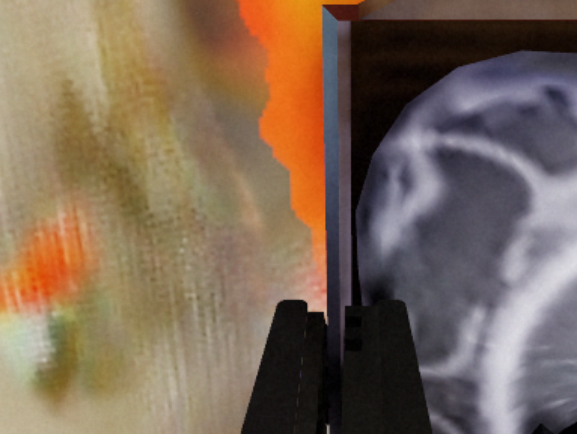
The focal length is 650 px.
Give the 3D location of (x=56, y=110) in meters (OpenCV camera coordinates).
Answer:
(-0.075, -0.035, 0.222)

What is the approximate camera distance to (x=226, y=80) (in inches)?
8.34

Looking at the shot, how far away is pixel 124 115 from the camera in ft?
0.721

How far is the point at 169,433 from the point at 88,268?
0.072 m

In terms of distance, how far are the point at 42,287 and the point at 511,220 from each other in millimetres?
203

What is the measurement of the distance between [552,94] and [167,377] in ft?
0.670

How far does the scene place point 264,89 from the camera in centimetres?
21.1

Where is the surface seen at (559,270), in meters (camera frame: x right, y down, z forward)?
(0.034, 0.007, 0.077)

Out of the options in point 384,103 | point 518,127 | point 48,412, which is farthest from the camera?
point 48,412

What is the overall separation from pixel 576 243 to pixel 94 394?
0.219m

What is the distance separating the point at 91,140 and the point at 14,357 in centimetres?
9.2

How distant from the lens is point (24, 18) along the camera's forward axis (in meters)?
0.215

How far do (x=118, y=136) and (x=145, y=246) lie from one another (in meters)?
0.039

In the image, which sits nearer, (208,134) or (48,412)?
(208,134)

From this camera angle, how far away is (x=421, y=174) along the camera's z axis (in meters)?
0.080

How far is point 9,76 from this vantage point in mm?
221

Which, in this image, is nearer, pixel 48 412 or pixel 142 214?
pixel 142 214

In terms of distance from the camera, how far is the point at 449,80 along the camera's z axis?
8.0 cm

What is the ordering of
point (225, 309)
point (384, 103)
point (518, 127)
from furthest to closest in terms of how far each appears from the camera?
point (225, 309), point (384, 103), point (518, 127)

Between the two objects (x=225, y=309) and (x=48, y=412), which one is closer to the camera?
(x=225, y=309)

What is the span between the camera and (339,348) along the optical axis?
0.232ft

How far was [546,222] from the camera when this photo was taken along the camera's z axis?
0.077 metres

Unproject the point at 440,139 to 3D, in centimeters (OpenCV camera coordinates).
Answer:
(1.9, -1.0, 8.0)
